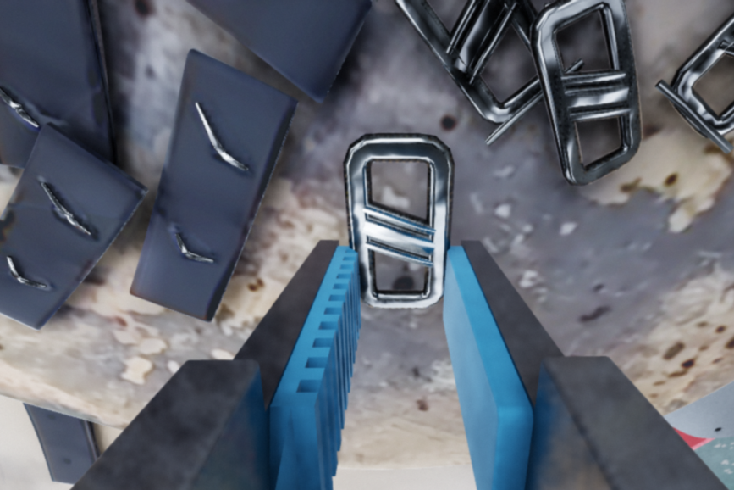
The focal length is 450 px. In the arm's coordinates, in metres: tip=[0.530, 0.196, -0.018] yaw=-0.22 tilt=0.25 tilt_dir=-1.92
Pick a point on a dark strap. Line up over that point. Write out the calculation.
Dark strap: pixel (62, 215)
Going straight down, the gripper lands at: (403, 222)
Error right in the picture: about -0.071 m
Error up in the picture: about 0.006 m
Picture right, in the arm's axes = (cos(yaw), sin(yaw)) = (cos(-0.22), sin(-0.22)) = (0.976, -0.218)
Picture up, in the arm's axes = (-sin(yaw), cos(yaw)) = (0.218, 0.976)
Move = error right * picture right + error up * picture up = -0.071 * (0.976, -0.218) + 0.006 * (0.218, 0.976) = (-0.068, 0.021) m
New position = tip + move = (0.530, 0.196) + (-0.068, 0.021) = (0.462, 0.217) m
Length of the move = sqrt((-0.068)^2 + 0.021^2) = 0.071 m
Lined up to begin with (within 0.02 m)? 0.071 >= 0.02, so no
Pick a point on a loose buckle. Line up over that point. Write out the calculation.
Loose buckle: pixel (581, 98)
Going straight down, the gripper lands at: (403, 222)
Error right in the picture: about 0.033 m
Error up in the picture: about 0.031 m
Picture right, in the arm's axes = (cos(yaw), sin(yaw)) = (cos(-0.22), sin(-0.22)) = (0.976, -0.218)
Picture up, in the arm's axes = (-sin(yaw), cos(yaw)) = (0.218, 0.976)
Move = error right * picture right + error up * picture up = 0.033 * (0.976, -0.218) + 0.031 * (0.218, 0.976) = (0.039, 0.023) m
New position = tip + move = (0.530, 0.196) + (0.039, 0.023) = (0.569, 0.219) m
Length of the move = sqrt(0.039^2 + 0.023^2) = 0.045 m
Lined up to begin with (within 0.02 m)? 0.045 >= 0.02, so no
